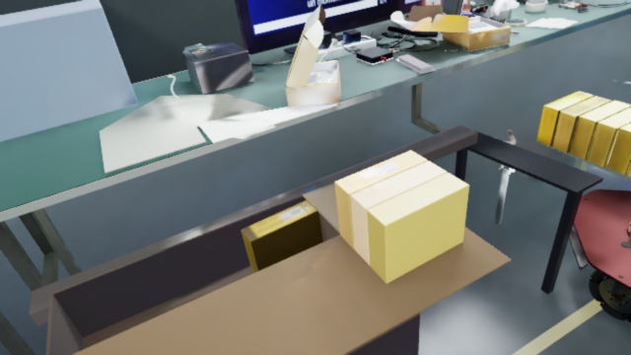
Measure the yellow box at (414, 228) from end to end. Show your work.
True span ≈ 24.2 cm
Edges: (368, 250), (467, 205)
Apparent span = √((467 − 368)² + (250 − 205)²) = 109 px
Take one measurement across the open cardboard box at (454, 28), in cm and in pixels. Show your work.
True span ≈ 45.8 cm
Edges: (391, 14), (509, 41)
Apparent span = √((509 − 391)² + (41 − 14)²) = 121 px
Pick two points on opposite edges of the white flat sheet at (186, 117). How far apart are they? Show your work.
True span ≈ 45.8 cm
Edges: (101, 144), (246, 99)
Apparent span = √((246 − 101)² + (144 − 99)²) = 152 px
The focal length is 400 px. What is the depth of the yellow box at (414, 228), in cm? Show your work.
Distance from the camera = focal length × true span / apparent span = 400 × 24.2 / 109 = 88.8 cm
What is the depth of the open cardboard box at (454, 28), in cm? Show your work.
Distance from the camera = focal length × true span / apparent span = 400 × 45.8 / 121 = 151.4 cm
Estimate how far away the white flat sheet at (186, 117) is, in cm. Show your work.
Distance from the camera = focal length × true span / apparent span = 400 × 45.8 / 152 = 120.5 cm
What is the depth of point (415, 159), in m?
0.986
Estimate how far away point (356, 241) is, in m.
0.953
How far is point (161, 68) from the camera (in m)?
1.674
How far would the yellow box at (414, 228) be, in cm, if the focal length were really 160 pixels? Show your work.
Distance from the camera = focal length × true span / apparent span = 160 × 24.2 / 109 = 35.5 cm
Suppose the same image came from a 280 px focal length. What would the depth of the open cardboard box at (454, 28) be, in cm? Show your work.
Distance from the camera = focal length × true span / apparent span = 280 × 45.8 / 121 = 106.0 cm
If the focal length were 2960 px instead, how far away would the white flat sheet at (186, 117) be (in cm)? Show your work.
Distance from the camera = focal length × true span / apparent span = 2960 × 45.8 / 152 = 891.9 cm
